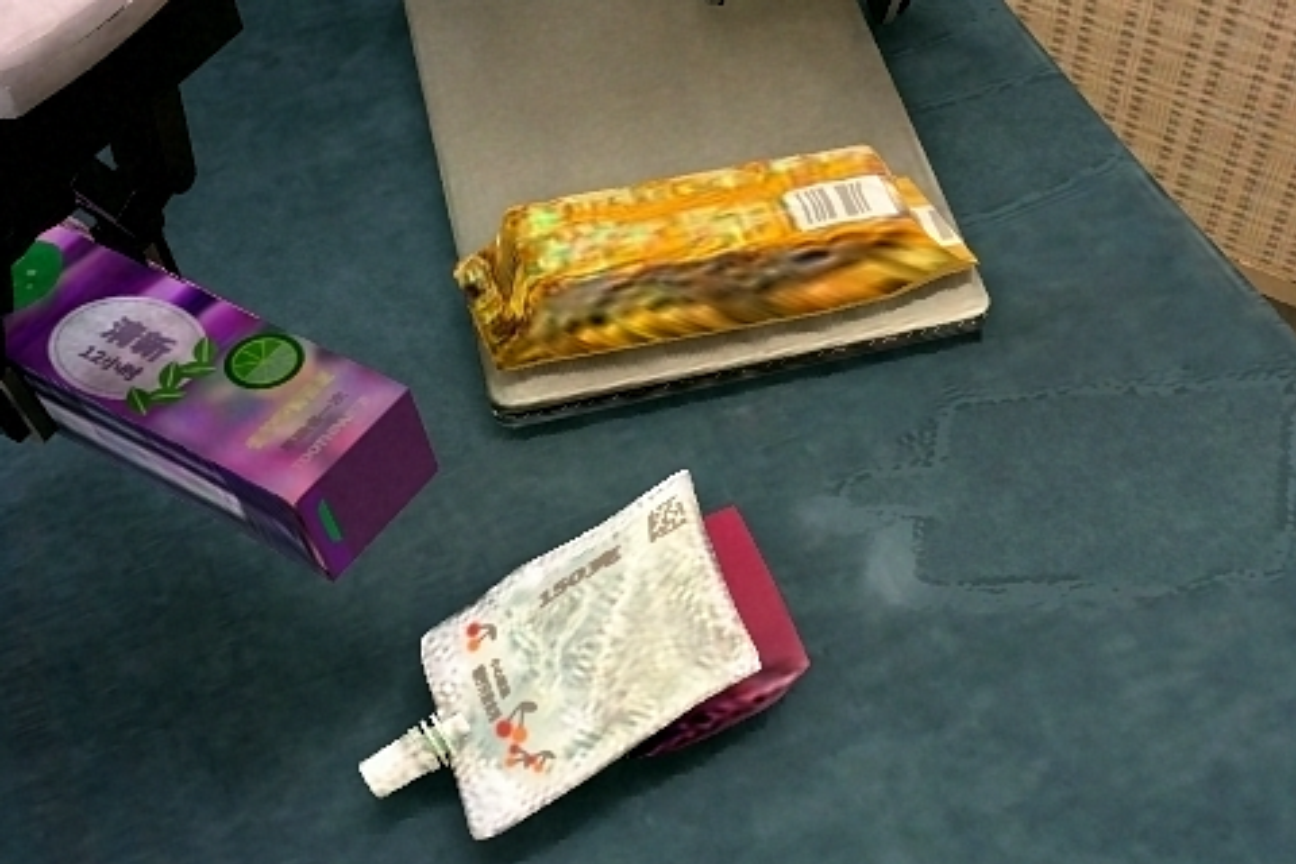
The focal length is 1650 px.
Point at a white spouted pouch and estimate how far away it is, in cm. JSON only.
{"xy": [552, 695], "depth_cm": 57.0}
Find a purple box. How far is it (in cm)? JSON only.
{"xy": [298, 422], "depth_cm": 51.3}
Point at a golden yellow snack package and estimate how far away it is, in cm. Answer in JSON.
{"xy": [808, 257], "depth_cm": 66.1}
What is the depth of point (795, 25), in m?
0.792
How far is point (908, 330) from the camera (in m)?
0.691
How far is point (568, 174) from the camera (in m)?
0.731
